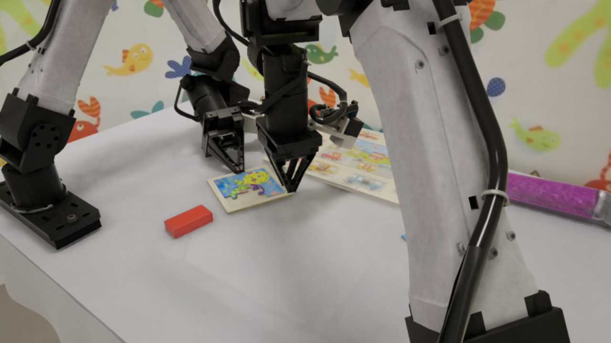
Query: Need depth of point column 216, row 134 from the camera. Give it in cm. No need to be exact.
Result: 72
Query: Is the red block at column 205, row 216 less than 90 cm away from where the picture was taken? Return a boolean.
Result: True
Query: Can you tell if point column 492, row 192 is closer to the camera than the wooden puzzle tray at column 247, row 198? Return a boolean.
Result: True
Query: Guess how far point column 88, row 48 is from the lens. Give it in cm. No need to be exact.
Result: 57
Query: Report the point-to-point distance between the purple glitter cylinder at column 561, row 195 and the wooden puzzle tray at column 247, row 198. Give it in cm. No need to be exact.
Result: 46
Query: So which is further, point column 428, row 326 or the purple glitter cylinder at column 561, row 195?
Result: purple glitter cylinder at column 561, row 195
